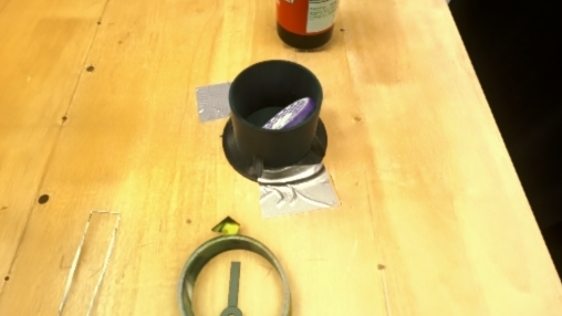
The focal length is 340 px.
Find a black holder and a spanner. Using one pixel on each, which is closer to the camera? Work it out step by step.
Black holder: pixel (295, 165), depth ≈ 31.5 cm
Spanner: pixel (236, 273), depth ≈ 27.2 cm
Compare the depths: 27.2 < 31.5
Closer to the camera: spanner
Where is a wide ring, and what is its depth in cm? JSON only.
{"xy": [263, 251], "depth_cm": 26.2}
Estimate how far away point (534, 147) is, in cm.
60.6
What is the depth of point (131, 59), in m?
0.388
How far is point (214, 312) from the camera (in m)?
0.260
